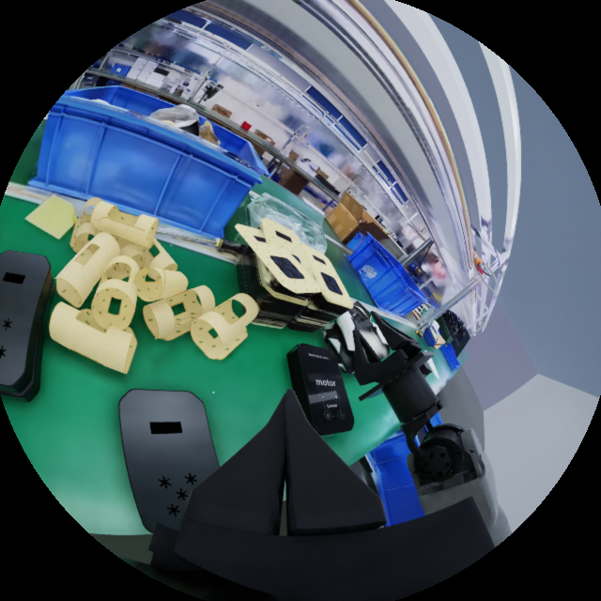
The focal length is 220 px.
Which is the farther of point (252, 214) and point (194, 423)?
point (252, 214)

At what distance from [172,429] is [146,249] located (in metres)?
0.260

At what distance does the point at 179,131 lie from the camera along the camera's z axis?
0.234 m

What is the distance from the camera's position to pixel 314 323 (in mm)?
395

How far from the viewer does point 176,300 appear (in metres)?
0.254

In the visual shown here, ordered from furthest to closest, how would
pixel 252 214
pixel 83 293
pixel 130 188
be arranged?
pixel 252 214
pixel 130 188
pixel 83 293

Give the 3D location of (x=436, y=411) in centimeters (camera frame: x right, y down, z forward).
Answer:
(15.5, 12.7, 19.1)

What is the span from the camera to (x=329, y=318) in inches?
15.48

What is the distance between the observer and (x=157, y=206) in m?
0.312

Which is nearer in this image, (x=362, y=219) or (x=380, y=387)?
(x=380, y=387)

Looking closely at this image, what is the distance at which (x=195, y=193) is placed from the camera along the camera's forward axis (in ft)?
1.089

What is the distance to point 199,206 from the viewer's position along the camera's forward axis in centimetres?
35.4

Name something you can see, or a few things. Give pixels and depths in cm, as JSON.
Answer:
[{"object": "black case", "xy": [322, 396], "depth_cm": 28.8}, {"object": "blue bin", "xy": [207, 184], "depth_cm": 32.8}, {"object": "cream printed panel", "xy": [274, 255], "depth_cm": 29.2}]

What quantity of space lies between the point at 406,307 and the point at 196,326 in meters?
1.015

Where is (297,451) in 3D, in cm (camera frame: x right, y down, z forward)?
(-0.1, 4.2, 5.0)

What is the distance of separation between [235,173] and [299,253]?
0.190 meters

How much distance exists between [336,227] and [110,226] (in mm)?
1170

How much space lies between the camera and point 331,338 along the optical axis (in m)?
0.426
